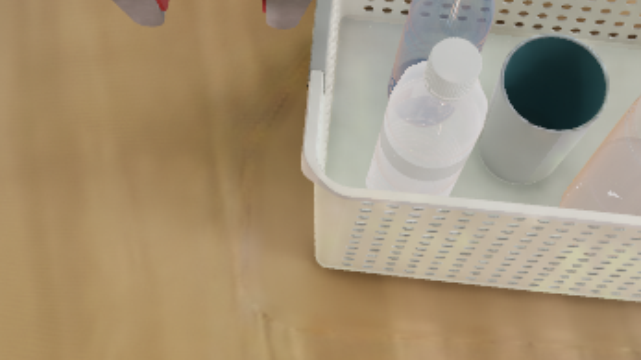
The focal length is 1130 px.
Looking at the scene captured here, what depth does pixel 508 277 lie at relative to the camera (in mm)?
847

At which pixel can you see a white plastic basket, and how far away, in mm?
[359, 45], 941 mm

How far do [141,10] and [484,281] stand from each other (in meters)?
0.355

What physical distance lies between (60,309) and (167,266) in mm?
87

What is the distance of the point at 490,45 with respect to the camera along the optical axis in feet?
3.113

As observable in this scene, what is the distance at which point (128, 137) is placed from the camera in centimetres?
90.4

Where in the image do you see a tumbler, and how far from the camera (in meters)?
(516, 130), 0.814 meters

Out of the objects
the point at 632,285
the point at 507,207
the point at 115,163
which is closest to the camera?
the point at 507,207

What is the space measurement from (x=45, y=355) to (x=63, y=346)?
1.5 centimetres

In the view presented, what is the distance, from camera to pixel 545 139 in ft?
2.649

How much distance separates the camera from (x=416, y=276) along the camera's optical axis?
86.8cm

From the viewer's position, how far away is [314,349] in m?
0.852

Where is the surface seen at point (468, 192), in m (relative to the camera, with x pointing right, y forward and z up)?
(0.118, 0.900, -0.010)

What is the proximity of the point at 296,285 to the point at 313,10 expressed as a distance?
9.52 inches

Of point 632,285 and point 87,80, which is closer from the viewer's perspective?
point 632,285

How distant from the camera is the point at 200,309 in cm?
85.8

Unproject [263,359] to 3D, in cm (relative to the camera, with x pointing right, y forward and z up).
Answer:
(-4.3, 84.7, -13.5)

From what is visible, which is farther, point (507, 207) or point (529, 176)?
point (529, 176)

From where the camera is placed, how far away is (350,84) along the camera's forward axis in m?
0.928

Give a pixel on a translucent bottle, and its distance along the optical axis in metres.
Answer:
(431,156), 0.748 metres
